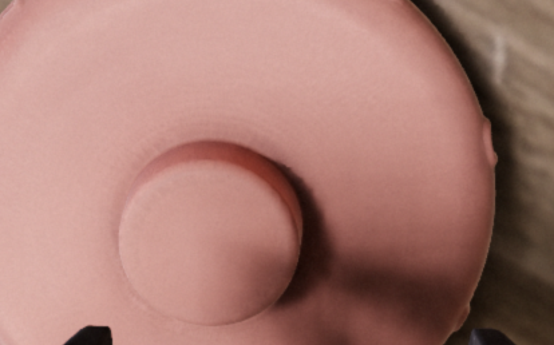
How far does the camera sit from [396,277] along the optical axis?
6.08 inches

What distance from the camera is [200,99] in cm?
14.5

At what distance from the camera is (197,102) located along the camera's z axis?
5.73 inches

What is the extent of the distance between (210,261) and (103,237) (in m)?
0.019

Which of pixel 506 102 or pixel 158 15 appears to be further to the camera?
pixel 506 102

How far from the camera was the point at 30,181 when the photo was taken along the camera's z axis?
151mm

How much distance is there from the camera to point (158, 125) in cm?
14.7

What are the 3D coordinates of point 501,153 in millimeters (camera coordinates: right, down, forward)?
(36, -3, 166)

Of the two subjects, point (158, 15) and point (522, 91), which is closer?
point (158, 15)

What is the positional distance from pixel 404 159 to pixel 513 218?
3.1 cm

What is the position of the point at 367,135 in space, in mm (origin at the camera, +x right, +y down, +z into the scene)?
(13, -5, 147)

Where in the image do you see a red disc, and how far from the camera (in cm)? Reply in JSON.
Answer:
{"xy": [293, 203], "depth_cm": 14.6}

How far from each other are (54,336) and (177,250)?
0.098ft

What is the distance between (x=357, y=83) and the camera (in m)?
0.144

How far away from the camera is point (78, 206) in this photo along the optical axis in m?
0.151

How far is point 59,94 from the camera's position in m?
0.146

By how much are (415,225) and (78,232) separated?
0.165 feet
